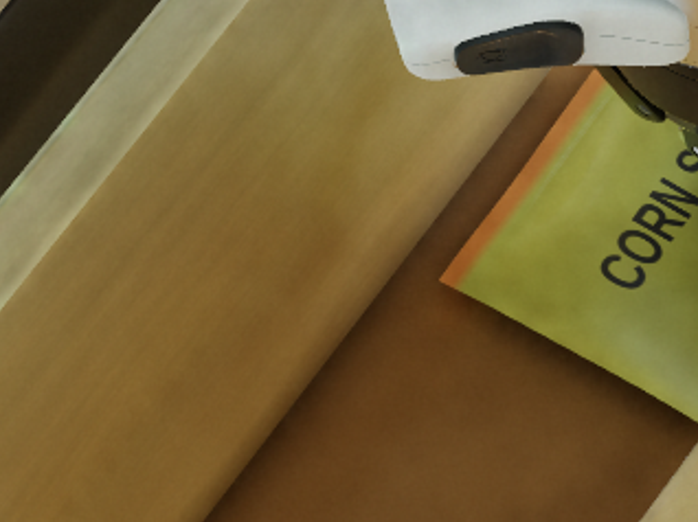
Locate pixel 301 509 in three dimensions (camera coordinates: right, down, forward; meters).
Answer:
(-0.013, 0.071, 1.068)

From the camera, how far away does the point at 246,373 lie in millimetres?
1048

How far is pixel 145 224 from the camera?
957 millimetres

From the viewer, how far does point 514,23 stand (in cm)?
85.2

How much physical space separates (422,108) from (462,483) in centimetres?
10.7

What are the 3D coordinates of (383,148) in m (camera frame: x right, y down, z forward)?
(0.009, -0.032, 1.046)

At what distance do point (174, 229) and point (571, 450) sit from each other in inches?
5.99

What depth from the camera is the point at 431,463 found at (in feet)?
3.496

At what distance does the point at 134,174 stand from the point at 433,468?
16.8 cm

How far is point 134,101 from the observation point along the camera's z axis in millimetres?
934

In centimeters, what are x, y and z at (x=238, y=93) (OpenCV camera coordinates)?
(-2.8, -4.3, 96.1)

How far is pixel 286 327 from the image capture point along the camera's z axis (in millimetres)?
1054

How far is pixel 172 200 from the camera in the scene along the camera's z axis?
96.1cm

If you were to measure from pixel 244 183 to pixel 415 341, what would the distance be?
0.114 metres

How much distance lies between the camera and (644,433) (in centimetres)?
105.6

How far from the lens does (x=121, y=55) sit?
0.939 metres
